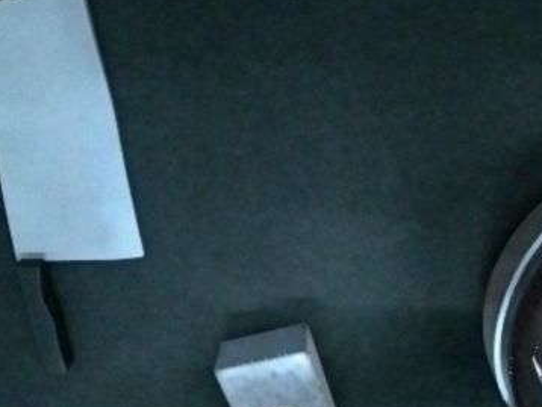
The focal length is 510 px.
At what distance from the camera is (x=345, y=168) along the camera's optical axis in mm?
179

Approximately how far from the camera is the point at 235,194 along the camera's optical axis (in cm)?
18.5

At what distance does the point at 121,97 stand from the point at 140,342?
0.333ft

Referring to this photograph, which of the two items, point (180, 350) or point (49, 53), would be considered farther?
point (180, 350)

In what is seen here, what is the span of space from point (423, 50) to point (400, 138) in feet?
0.104

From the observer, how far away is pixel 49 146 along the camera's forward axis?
0.586 feet

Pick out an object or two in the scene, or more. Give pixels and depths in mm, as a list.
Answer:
- cleaver [64,96]: 173 mm
- small white block [249,368]: 183 mm

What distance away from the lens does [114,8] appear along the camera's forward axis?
6.56 inches

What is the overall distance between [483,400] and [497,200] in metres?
0.096

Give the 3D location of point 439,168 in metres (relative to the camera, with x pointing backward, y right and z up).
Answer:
(-0.176, 0.060, 0.013)

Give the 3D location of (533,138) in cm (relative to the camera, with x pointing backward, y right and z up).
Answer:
(-17.0, 9.5, 2.5)

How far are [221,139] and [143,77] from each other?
36mm

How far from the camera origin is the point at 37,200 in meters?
0.185

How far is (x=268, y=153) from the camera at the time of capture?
0.179 m

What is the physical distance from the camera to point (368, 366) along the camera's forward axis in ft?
0.670

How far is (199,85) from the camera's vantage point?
0.173 m
